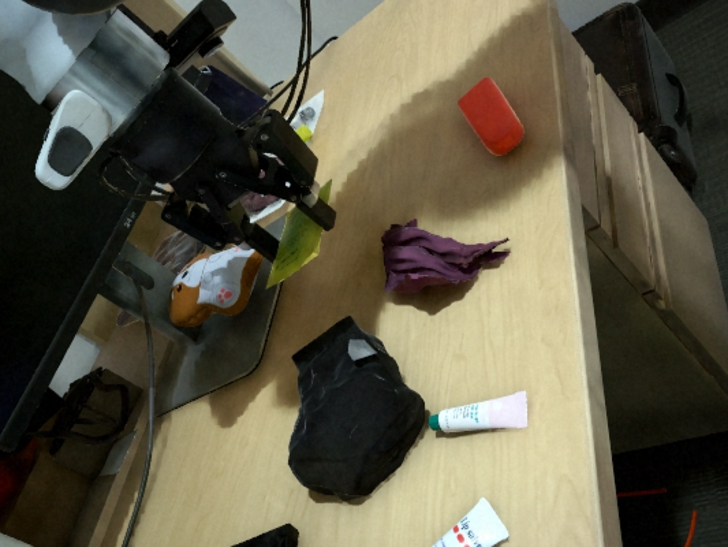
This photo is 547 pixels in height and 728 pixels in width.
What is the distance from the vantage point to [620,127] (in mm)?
1087

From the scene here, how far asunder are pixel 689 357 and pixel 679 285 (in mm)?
106

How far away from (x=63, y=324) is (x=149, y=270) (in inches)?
7.71

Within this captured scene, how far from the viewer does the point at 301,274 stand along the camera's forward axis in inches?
30.55

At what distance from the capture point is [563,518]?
15.11 inches

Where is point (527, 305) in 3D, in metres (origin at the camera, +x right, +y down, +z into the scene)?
(0.117, 0.023, 0.499)

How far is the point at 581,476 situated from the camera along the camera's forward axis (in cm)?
39.1

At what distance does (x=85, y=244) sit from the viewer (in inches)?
27.51

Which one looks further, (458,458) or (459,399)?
(459,399)

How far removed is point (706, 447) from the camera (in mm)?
1146

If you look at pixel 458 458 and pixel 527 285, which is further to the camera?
pixel 527 285

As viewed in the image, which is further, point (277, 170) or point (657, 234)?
point (657, 234)

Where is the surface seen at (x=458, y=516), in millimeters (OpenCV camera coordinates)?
(59, 151, 434)

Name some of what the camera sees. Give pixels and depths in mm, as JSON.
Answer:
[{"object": "maroon cloth", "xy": [414, 260], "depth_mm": 605}, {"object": "red elongated case", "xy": [500, 126], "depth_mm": 630}, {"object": "small white tube", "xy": [507, 415], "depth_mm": 446}, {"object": "wooden furniture", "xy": [683, 296], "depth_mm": 1005}, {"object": "black cloth", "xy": [365, 417], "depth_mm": 489}, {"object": "yellow-green packet", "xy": [299, 252], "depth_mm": 557}]

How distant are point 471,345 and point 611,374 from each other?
64.0 centimetres

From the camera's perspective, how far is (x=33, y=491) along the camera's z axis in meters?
0.755

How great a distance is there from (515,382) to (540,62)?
1.184ft

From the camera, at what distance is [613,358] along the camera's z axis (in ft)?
3.420
